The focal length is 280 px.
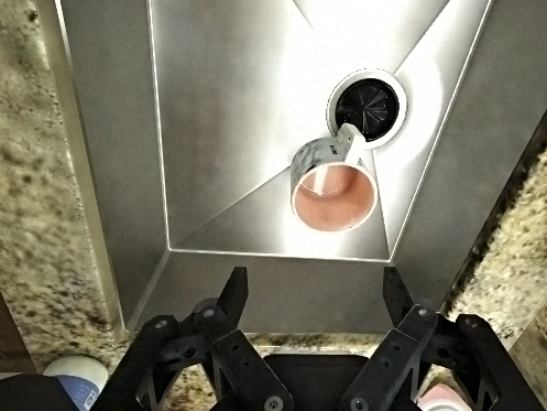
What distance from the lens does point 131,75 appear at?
283 millimetres

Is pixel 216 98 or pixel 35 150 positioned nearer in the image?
pixel 35 150

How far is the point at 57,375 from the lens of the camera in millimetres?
349

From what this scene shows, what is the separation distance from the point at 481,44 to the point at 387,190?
8.88 inches

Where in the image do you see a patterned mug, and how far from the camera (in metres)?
(337, 206), 0.390 metres

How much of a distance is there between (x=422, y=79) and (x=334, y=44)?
12.6cm

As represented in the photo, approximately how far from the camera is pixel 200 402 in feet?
1.426

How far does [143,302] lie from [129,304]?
35 millimetres

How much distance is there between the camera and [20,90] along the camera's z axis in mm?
202

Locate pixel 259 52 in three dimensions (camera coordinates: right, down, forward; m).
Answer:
(-0.013, -0.184, 0.312)

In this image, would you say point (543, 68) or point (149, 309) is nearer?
point (543, 68)

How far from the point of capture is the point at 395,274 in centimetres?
15.7

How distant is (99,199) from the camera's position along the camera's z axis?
0.891 ft

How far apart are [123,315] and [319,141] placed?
0.304 m

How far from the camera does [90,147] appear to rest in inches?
9.58

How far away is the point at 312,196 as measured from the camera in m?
0.412

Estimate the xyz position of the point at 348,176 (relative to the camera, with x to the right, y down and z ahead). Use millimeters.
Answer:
(116, -46, 396)

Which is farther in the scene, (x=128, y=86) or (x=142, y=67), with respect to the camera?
(x=142, y=67)
